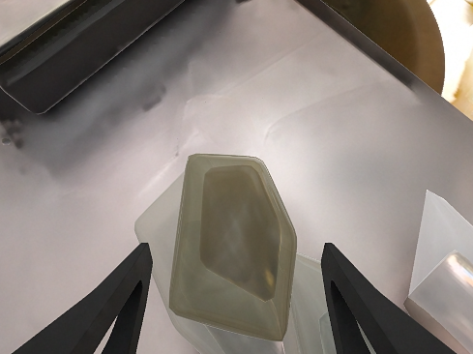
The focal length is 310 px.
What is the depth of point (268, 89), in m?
0.22
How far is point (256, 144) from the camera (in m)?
0.21
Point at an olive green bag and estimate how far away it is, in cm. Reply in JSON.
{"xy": [254, 273], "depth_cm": 11.9}
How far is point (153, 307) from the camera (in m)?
0.17
